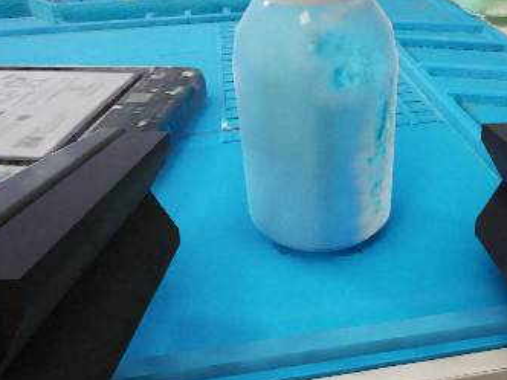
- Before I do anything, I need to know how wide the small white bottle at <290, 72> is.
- ~3.0cm
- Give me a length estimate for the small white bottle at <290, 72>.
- ~4.8cm
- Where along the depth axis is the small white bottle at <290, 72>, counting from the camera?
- ~9.6cm
